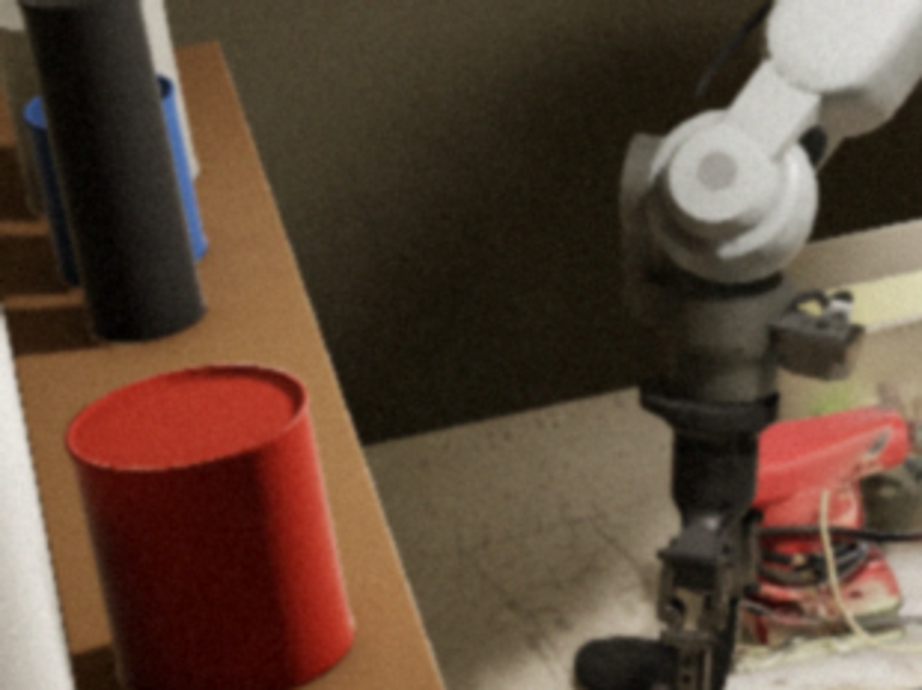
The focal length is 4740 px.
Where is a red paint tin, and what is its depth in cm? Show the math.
Position in the image: (236, 608)
Edges: (95, 564), (329, 511)
Size in pixels = √((329 - 95)² + (564 - 511)²) = 240 px
True size ≈ 10.7 cm
Depth = focal length · true size / size in pixels = 4740 · 10.7 / 240 = 211.3 cm
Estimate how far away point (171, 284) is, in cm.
250.0
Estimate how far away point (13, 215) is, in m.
2.70
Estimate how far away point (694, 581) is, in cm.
266.2
